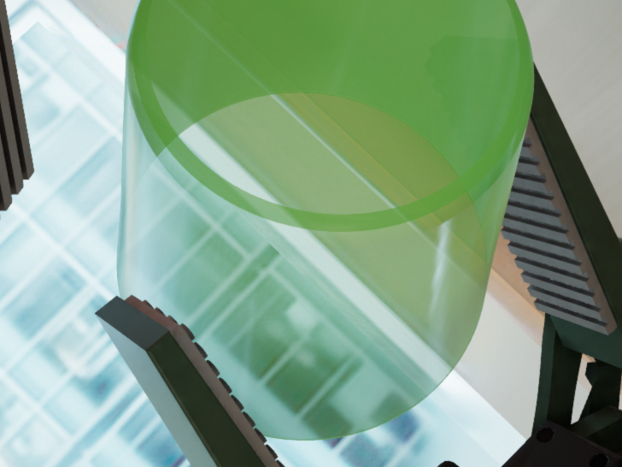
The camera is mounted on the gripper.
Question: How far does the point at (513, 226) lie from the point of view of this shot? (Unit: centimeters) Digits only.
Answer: 21.4

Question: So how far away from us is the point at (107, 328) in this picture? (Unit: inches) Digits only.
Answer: 6.8

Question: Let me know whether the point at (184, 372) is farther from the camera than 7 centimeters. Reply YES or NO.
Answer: YES

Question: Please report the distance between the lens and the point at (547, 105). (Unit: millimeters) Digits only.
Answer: 189

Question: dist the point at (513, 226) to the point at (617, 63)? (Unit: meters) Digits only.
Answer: 0.325

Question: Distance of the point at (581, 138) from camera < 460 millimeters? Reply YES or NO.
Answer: NO

